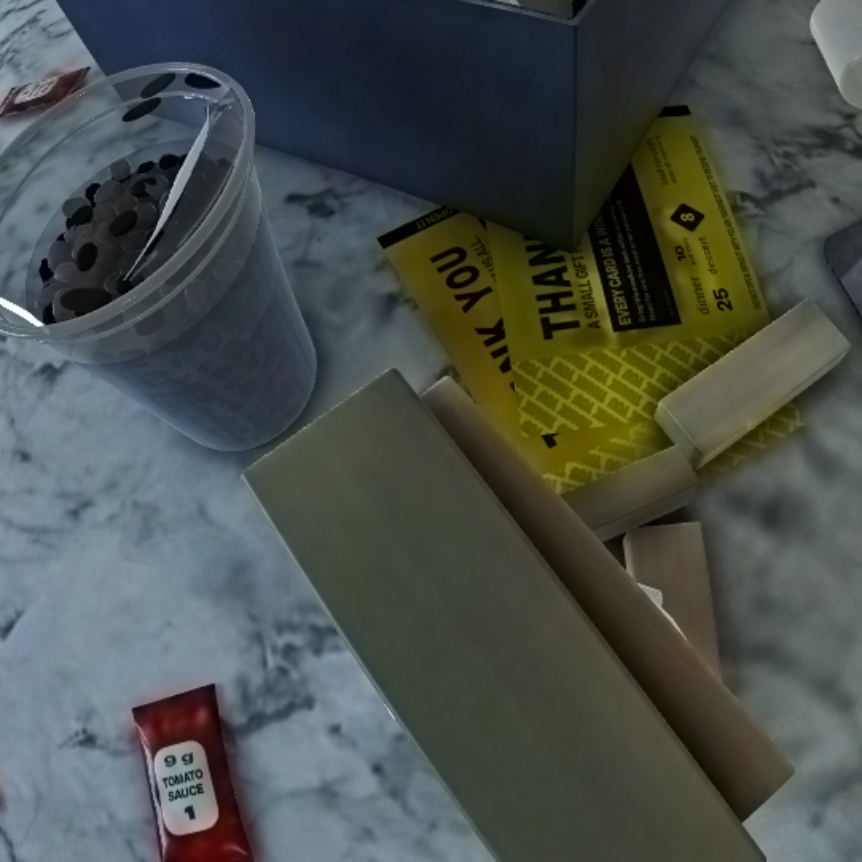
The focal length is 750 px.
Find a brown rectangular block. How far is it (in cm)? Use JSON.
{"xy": [502, 677], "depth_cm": 8.1}
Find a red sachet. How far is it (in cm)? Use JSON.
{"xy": [187, 835], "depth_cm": 23.0}
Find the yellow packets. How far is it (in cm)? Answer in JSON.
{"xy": [560, 309], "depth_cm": 27.6}
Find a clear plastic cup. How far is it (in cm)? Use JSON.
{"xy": [163, 338], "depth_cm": 18.5}
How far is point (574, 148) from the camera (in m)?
0.224
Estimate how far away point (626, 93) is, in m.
0.243
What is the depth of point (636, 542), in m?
0.233
